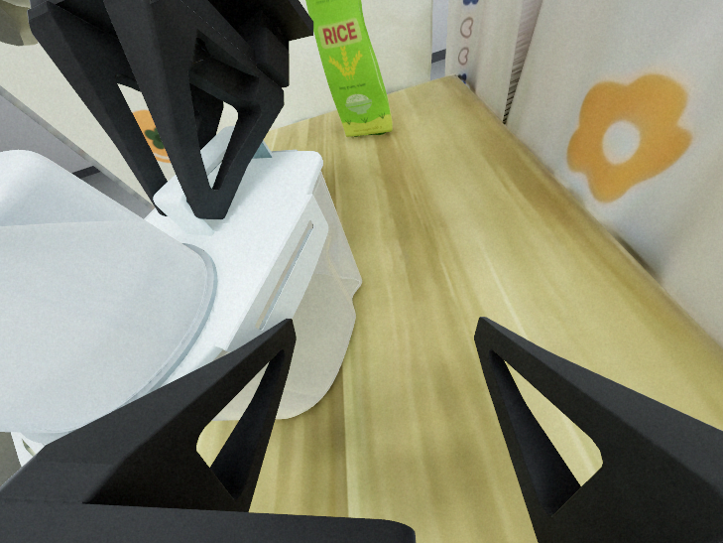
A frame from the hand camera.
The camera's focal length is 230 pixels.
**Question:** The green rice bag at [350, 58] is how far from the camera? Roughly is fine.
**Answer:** roughly 34 cm

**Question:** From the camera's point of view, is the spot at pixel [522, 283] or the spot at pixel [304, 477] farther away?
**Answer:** the spot at pixel [522, 283]

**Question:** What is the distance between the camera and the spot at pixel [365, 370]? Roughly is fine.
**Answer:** roughly 22 cm

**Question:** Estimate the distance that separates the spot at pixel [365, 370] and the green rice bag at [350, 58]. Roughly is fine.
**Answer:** roughly 43 cm

